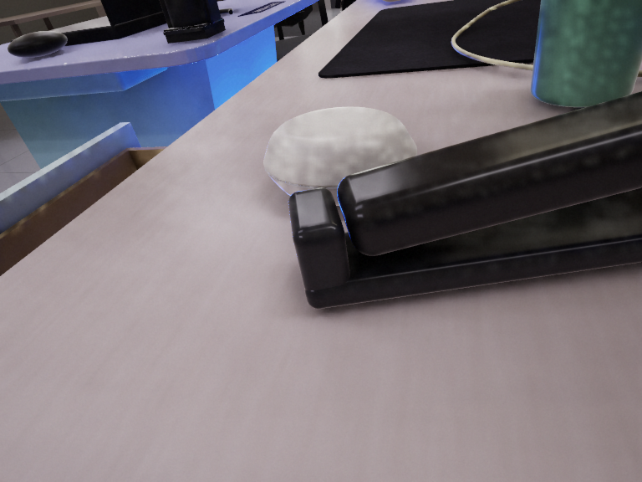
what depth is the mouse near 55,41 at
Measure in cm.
63.0

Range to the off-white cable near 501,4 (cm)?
33.4

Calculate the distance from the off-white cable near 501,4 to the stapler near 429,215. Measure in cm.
34.0

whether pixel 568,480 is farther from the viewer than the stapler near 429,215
nope

